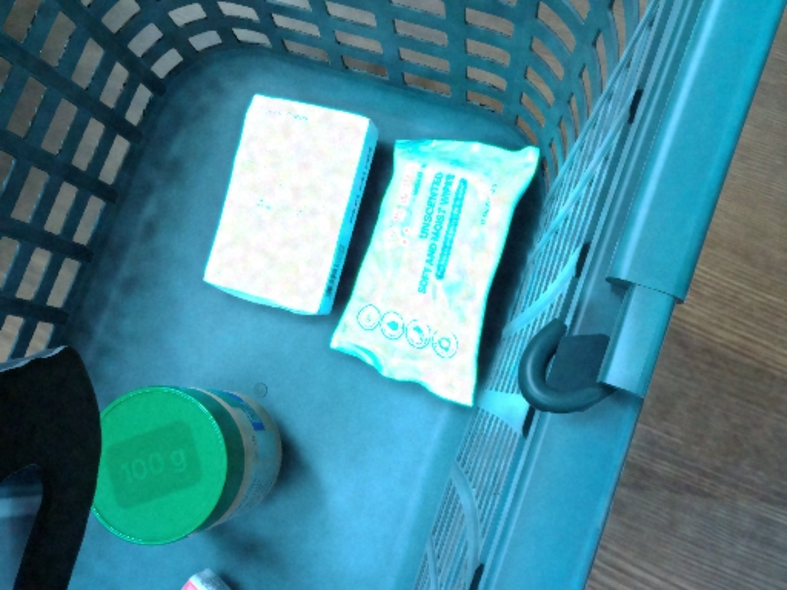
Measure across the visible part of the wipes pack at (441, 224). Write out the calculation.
Physical span ≈ 12.6 cm
Endpoints: (399, 379), (464, 141)
Apparent span = √((464 - 399)² + (379 - 141)²) = 247 px
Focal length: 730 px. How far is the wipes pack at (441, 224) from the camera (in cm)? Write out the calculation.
Distance = focal length × physical span / apparent span = 730 × 12.6 / 247 = 37.2 cm
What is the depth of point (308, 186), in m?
0.379
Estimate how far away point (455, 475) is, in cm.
33.1
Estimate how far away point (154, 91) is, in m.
0.408
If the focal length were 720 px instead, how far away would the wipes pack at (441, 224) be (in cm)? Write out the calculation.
Distance = focal length × physical span / apparent span = 720 × 12.6 / 247 = 36.7 cm
